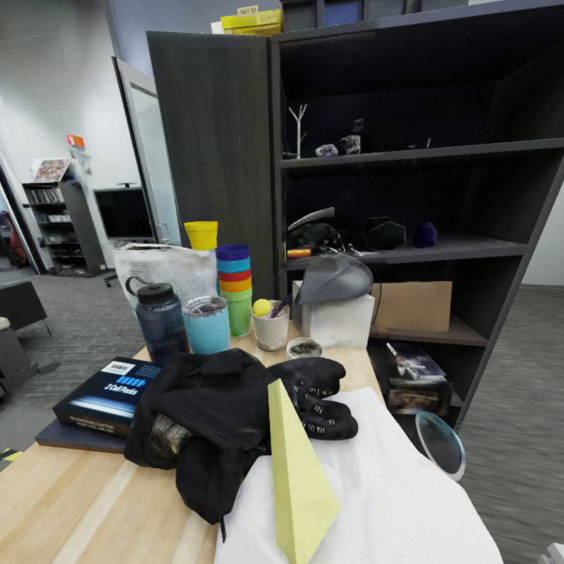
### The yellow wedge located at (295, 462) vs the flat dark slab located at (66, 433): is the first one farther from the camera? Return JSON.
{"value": false}

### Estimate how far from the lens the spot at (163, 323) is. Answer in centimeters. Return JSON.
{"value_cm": 40.9}

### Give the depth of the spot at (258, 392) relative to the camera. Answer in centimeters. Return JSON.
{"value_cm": 33.3}

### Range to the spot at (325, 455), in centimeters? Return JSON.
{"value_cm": 30.3}

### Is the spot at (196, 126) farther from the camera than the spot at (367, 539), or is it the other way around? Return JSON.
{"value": "spot at (196, 126)"}

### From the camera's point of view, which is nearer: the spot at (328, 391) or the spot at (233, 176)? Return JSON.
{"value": "spot at (328, 391)"}

